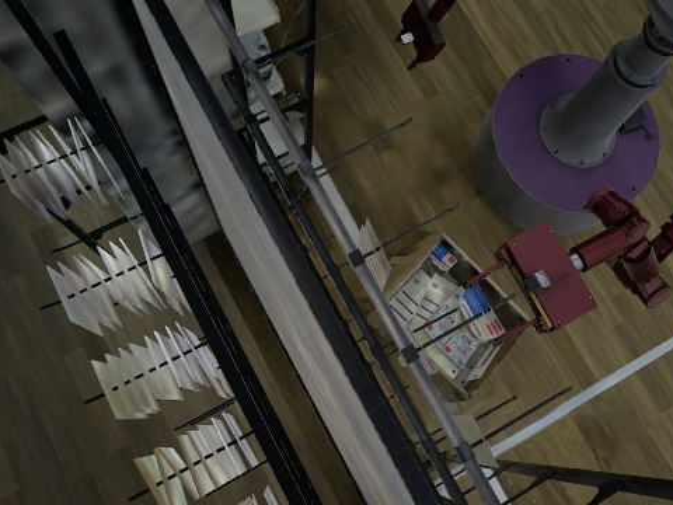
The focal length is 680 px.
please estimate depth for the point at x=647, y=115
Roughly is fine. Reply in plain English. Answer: It's roughly 2.2m from the lens.
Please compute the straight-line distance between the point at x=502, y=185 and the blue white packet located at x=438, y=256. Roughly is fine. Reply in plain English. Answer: approx 0.3m
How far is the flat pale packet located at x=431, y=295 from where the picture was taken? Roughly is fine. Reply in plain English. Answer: It's about 2.1m away.
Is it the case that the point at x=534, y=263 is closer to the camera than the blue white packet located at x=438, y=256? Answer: Yes.
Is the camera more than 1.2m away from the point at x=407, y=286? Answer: Yes.
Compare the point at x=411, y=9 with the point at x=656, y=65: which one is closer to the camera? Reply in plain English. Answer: The point at x=656, y=65 is closer.
